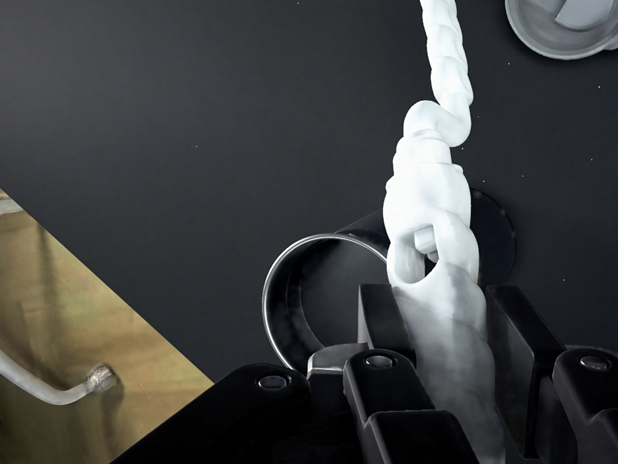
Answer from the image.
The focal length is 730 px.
(1) Which is nearer to us in this shot, the point at [559, 283] or the point at [125, 177]? Reply in plain English.
Solution: Between the point at [559, 283] and the point at [125, 177], the one closer to the camera is the point at [559, 283].
(2) I want to know how far the point at [90, 141] is from the point at [597, 110]. Measure in centimeters. Reply in plain English.
Solution: The point at [90, 141] and the point at [597, 110] sit about 47cm from each other.
(3) Is the camera closer to the point at [436, 207] than to the point at [423, 52]? Yes or no?
Solution: Yes.
(4) Compute the norm of the vector from the point at [423, 52] to the point at [125, 177]. Measure in centimeters. Reply in plain English.
Solution: The point at [423, 52] and the point at [125, 177] are 31cm apart.
